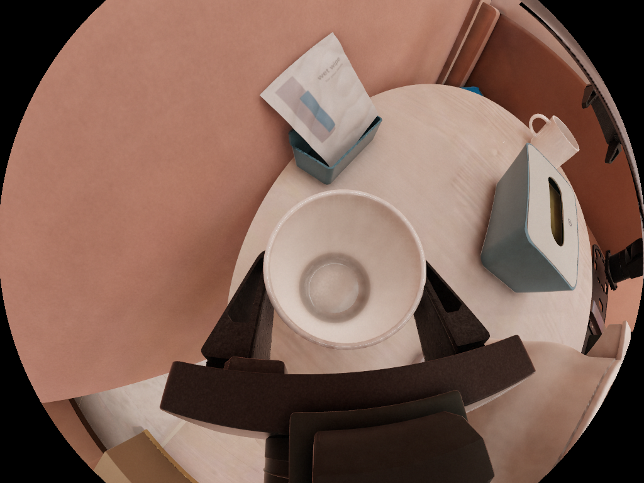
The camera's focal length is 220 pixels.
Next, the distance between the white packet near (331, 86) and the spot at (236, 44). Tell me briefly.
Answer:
They're about 105 mm apart.
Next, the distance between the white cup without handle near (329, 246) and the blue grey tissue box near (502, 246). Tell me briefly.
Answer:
They're about 182 mm apart.
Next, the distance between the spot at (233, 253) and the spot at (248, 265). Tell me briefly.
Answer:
They're about 97 mm apart.
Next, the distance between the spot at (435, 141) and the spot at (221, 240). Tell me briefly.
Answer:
They're about 328 mm apart.
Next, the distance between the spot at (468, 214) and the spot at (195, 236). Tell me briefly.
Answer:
They're about 324 mm apart.
